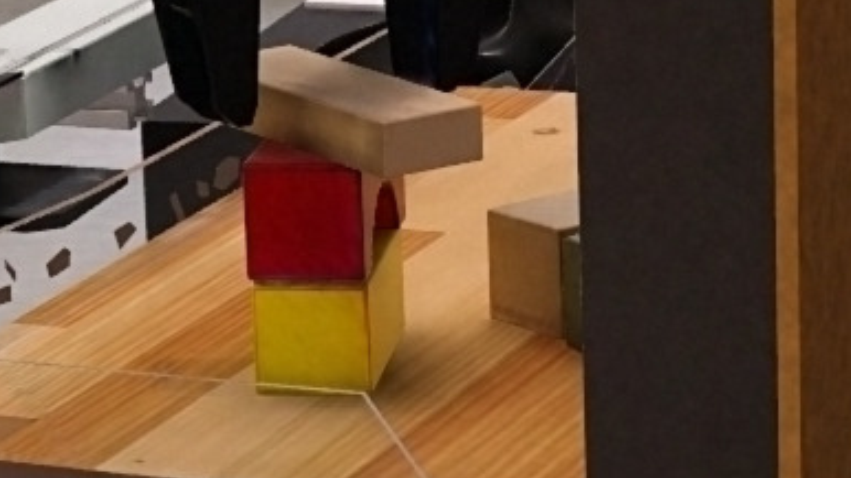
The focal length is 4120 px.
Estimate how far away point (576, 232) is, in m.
1.055
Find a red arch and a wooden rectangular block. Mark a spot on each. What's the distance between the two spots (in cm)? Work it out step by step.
Red arch: at (303, 205), depth ~ 100.6 cm
Wooden rectangular block: at (386, 144), depth ~ 98.3 cm
Gap across the image ~ 2.5 cm
Depth gap = 100.6 - 98.3 = 2.3 cm
Straight-line distance = sqrt(gap across the image**2 + depth gap**2) = sqrt(2.5**2 + 2.3**2) = 3.4 cm
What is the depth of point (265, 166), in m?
1.006
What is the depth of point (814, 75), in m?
0.889
